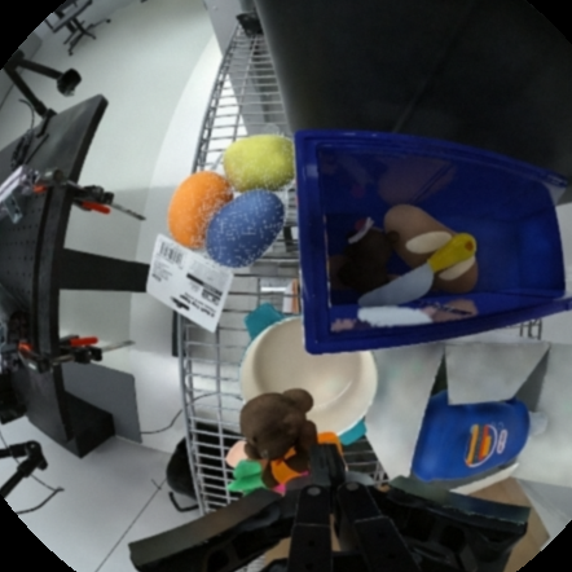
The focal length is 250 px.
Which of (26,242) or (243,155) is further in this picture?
(26,242)

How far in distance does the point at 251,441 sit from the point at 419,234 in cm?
21.7

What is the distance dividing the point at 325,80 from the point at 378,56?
47 mm

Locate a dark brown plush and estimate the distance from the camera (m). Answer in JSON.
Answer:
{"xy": [369, 258], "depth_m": 0.218}

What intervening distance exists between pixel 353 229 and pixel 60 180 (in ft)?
1.289

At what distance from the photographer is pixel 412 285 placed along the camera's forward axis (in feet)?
0.692

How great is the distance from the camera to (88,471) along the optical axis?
673 mm

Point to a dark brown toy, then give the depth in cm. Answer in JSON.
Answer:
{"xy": [265, 430], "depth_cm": 10.9}

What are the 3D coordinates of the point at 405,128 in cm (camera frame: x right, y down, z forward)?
(11.6, -15.5, 19.3)

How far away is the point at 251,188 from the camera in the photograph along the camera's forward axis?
23.7 cm

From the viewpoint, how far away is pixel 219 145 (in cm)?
104.0

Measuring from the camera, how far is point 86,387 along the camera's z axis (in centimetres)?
103.9

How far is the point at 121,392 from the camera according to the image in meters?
1.025

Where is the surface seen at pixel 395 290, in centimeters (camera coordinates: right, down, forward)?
(10.0, 0.4, 21.5)

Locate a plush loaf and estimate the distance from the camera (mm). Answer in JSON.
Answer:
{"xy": [418, 241], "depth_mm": 211}

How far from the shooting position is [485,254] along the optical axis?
0.249 meters

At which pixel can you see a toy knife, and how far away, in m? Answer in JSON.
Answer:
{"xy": [399, 289], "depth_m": 0.214}

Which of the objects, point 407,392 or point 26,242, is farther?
point 26,242

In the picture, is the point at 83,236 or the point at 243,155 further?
the point at 83,236

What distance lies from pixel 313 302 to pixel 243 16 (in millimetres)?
474

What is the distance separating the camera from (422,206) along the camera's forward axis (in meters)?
0.230
